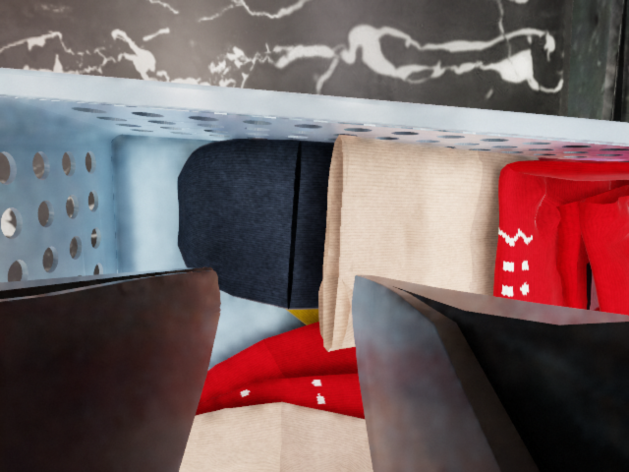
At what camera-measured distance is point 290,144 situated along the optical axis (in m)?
0.149

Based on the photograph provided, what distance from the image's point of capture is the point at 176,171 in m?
0.172

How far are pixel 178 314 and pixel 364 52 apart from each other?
0.155 metres

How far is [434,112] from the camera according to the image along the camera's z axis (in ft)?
0.326

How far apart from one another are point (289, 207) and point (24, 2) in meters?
0.134

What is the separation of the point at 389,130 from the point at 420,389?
0.085 meters

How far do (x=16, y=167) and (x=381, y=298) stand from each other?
109 millimetres

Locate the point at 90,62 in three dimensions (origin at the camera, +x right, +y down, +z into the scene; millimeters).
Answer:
(-94, -73, 160)

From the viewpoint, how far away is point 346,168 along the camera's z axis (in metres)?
0.123

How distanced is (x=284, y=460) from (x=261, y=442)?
0.017 metres

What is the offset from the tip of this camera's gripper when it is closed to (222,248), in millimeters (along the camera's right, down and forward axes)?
(-33, 0, 78)

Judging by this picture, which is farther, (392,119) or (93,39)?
(93,39)

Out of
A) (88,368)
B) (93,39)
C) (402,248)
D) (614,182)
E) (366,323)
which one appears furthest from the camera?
(614,182)

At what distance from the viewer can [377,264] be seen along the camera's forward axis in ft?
0.437

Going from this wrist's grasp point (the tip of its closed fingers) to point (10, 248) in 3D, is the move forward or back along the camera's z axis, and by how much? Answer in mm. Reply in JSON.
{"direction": "forward", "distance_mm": 18}

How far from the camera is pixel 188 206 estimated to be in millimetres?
166

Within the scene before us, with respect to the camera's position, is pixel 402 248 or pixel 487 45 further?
pixel 487 45

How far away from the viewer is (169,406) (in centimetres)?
6.1

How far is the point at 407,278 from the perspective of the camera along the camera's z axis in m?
0.142

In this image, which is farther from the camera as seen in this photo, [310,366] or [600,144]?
[310,366]

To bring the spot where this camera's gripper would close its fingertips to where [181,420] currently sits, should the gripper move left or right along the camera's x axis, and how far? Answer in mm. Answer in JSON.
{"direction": "left", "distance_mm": 17}

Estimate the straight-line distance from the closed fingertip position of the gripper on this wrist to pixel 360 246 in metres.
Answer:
0.049

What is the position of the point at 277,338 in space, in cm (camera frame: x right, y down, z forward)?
(-1.7, 4.8, 17.9)

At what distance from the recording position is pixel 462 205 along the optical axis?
145 millimetres

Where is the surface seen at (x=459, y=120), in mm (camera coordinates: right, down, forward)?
(38, -31, 101)

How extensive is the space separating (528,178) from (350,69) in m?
0.090

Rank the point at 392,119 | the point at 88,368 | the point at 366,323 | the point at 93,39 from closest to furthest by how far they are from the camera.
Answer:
the point at 88,368 < the point at 366,323 < the point at 392,119 < the point at 93,39
